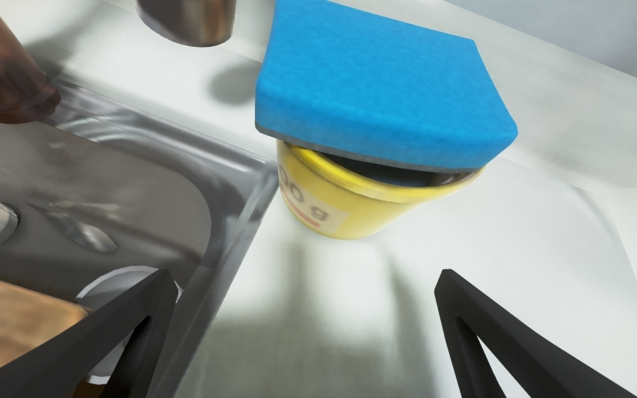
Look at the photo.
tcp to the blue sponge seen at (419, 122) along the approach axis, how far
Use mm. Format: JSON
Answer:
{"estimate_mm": 22}
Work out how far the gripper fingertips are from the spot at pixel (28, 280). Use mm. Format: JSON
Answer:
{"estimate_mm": 345}
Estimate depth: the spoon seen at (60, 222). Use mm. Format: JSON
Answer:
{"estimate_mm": 299}
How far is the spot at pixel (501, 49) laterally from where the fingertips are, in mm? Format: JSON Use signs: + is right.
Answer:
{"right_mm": 152}
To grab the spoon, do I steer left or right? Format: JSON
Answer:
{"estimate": "left"}
